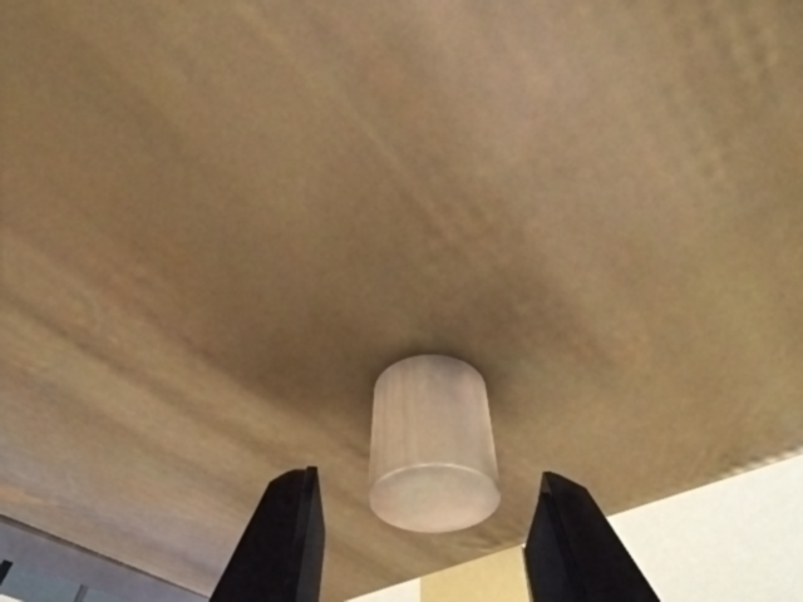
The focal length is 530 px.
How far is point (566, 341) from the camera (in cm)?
12.7
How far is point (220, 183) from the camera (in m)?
0.101
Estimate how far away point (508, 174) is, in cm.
9.9
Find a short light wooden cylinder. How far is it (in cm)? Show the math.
Location: (451, 433)
Opposite edges: (434, 355), (434, 533)
Span in pixels = 533 − 355 = 178 px
Real span ≈ 4.1 cm
Depth = focal length × real span / span in pixels = 530 × 4.1 / 178 = 12.2 cm
